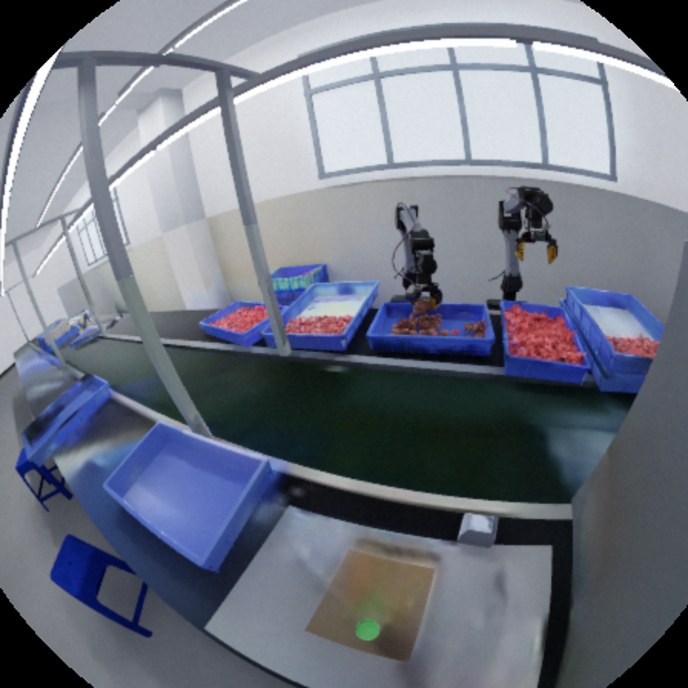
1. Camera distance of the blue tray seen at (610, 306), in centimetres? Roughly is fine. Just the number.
89
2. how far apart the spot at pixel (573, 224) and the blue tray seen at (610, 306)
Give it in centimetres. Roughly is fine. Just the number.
121
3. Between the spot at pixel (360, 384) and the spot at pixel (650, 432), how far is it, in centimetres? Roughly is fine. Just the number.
78
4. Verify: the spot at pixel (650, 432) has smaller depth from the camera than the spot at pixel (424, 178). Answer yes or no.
yes
